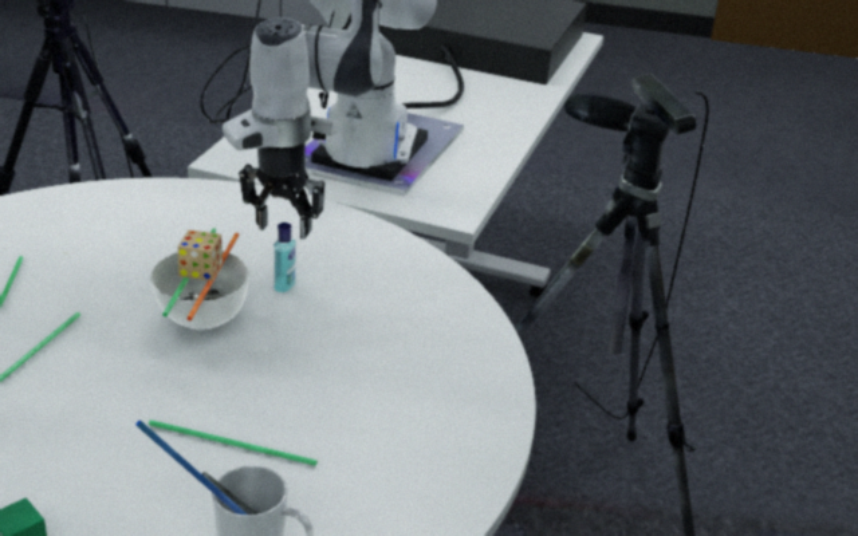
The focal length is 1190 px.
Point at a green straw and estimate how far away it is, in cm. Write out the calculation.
Pixel: (215, 438)
Opposite edges: (148, 422), (317, 463)
Size in the image = √((317 - 148)² + (463 - 422)²) = 174 px
Real size ≈ 24.9 cm
Depth = focal length · real size / size in the image = 1190 · 24.9 / 174 = 170.3 cm
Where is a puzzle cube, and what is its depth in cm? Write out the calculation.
Pixel: (192, 248)
Opposite edges: (196, 278), (202, 232)
Size in the image = √((202 - 196)² + (278 - 232)²) = 46 px
Real size ≈ 7.3 cm
Depth = focal length · real size / size in the image = 1190 · 7.3 / 46 = 188.8 cm
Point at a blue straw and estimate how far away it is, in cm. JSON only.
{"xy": [219, 493], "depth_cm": 142.0}
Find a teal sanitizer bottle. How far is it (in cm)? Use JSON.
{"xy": [287, 265], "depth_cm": 194.7}
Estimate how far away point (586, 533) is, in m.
2.576
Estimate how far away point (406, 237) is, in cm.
214.8
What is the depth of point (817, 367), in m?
3.153
